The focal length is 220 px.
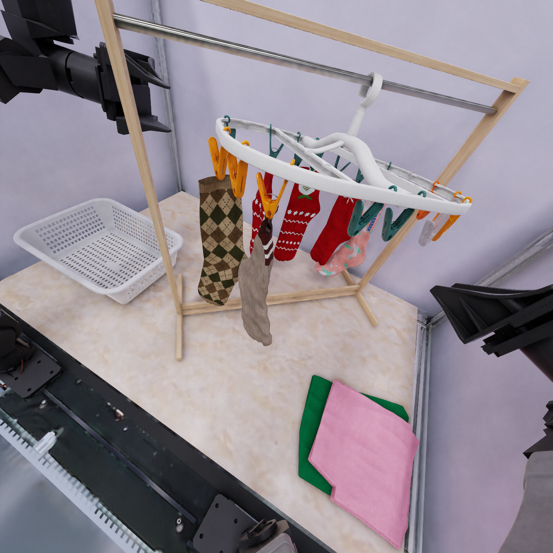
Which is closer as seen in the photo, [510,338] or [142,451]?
[510,338]

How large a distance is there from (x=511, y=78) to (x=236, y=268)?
65.7 cm

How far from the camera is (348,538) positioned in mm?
415

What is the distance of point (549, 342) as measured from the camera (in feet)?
0.71

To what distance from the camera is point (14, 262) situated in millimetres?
671

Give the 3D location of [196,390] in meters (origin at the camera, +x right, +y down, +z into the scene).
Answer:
(-0.187, 0.265, 0.524)

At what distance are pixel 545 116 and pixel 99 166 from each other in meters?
1.16

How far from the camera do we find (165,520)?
0.38 m

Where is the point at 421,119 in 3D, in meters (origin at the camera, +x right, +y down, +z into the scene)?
(0.346, -0.373, 0.535)

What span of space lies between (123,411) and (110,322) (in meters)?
0.23

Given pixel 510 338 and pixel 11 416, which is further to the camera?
pixel 11 416

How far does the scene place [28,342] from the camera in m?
0.50

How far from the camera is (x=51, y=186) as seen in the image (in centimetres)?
66.1

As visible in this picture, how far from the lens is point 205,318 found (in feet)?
2.12

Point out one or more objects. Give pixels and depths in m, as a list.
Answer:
- white plastic basket (30, 237): 0.604 m
- green cloth (315, 411): 0.536 m
- wooden rack (106, 17): 0.209 m
- grey sock (256, 309): 0.388 m
- white hanger (415, 195): 0.264 m
- red patterned sock (308, 209): 0.635 m

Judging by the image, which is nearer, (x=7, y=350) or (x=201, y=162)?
(x=7, y=350)

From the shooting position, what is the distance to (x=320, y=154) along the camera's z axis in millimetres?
540

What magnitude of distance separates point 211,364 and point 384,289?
2.235 ft
